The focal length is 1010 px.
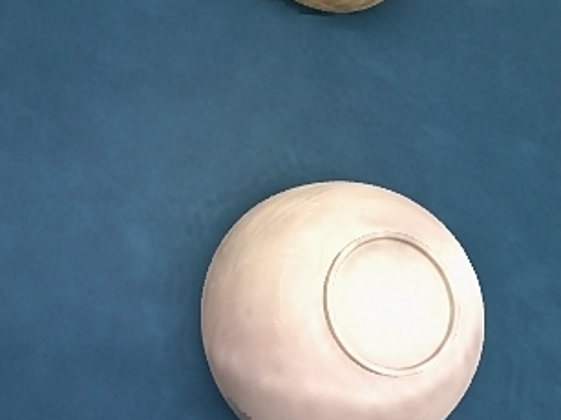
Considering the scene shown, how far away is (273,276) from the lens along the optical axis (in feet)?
1.223

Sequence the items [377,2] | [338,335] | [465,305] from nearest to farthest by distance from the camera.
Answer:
1. [338,335]
2. [465,305]
3. [377,2]

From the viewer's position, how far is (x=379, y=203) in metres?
0.389

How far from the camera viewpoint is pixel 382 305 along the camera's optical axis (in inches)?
14.72

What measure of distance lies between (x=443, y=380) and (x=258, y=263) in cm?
8.1

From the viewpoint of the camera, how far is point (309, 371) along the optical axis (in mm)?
365

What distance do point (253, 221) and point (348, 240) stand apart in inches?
1.77

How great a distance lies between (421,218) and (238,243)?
2.84 inches

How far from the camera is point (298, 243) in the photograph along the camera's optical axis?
0.375 m

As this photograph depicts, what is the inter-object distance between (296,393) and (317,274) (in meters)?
0.044

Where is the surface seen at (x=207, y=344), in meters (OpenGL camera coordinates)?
(-0.029, -0.053, -0.401)

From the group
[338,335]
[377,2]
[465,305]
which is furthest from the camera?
[377,2]

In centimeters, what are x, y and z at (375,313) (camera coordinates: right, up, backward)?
(3.5, -3.8, -37.2)

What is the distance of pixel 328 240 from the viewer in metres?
0.374

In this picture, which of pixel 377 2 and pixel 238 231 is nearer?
pixel 238 231

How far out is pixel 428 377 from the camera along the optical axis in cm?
37.5

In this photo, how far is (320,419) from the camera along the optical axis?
1.224 feet

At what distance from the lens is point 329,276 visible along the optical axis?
1.201 feet

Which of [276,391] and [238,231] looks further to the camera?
[238,231]

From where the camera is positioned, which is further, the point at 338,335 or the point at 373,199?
the point at 373,199

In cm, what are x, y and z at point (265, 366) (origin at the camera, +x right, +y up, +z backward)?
(-0.5, -5.8, -37.3)

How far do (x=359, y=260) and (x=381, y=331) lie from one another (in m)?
0.027

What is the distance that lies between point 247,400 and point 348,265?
6.7cm
